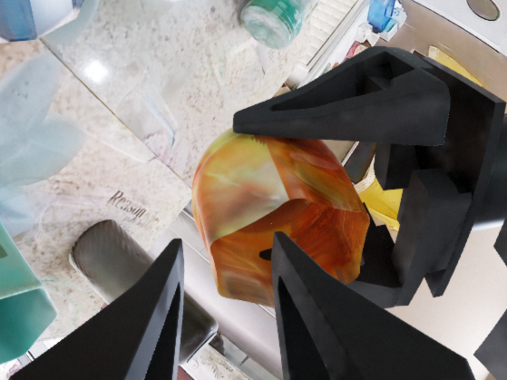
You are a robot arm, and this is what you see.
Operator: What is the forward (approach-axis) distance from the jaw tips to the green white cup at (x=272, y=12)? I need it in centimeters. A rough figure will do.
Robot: around 27cm
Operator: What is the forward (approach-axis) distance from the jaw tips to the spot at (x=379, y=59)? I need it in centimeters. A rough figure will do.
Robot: around 5cm
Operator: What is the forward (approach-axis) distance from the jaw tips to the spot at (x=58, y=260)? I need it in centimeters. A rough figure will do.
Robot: around 17cm
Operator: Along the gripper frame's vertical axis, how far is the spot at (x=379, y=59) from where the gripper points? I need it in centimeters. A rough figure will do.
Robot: 6cm up
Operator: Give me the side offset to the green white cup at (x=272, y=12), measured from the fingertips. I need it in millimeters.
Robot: 55mm to the right
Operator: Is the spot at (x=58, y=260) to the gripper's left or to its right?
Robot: left
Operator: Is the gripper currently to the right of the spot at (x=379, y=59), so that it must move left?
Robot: no
